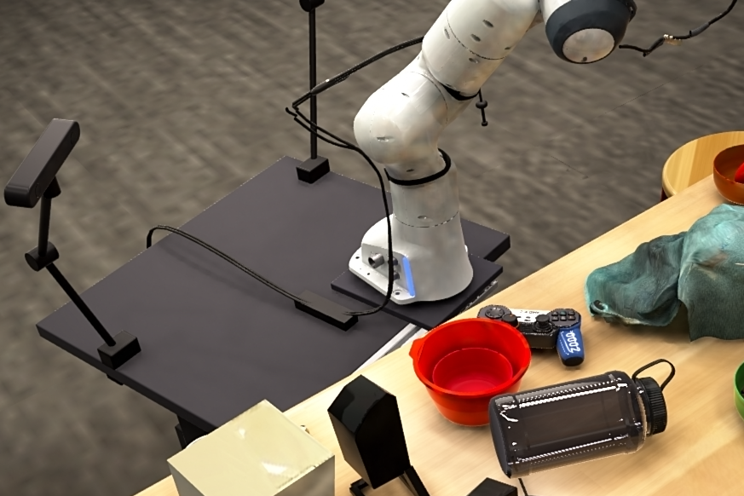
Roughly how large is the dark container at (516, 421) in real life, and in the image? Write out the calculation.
Real span ≈ 18.7 cm
Edge pixels: (492, 440), (648, 405)
Span in the image = √((648 − 492)² + (440 − 405)²) = 160 px
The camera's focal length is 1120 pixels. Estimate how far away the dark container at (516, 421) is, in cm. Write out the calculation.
Distance = focal length × real span ÷ span in the image = 1120 × 18.7 ÷ 160 = 130.9 cm
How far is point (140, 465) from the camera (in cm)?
277.6
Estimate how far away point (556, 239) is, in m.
3.30
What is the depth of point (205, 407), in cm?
178.6
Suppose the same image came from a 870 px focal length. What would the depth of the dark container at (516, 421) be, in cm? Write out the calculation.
Distance = focal length × real span ÷ span in the image = 870 × 18.7 ÷ 160 = 101.7 cm
